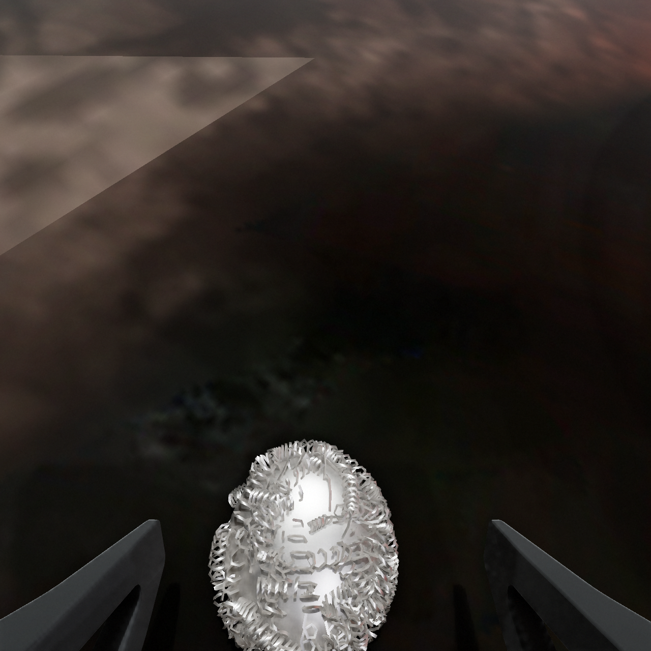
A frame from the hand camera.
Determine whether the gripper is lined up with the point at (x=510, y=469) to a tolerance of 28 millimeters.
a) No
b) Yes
a)
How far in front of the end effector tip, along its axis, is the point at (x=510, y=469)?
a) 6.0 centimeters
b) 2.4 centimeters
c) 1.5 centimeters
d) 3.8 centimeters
d)
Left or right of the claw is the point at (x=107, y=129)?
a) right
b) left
b)
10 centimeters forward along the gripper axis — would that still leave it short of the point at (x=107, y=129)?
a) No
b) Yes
b)
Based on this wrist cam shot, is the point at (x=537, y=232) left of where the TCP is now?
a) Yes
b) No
b)
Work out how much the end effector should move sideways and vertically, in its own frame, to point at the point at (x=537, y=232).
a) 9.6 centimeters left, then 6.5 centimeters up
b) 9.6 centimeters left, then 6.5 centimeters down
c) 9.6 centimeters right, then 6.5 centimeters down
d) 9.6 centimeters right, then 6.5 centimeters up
d)
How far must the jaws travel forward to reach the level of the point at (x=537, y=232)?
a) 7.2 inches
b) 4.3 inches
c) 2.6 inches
b)
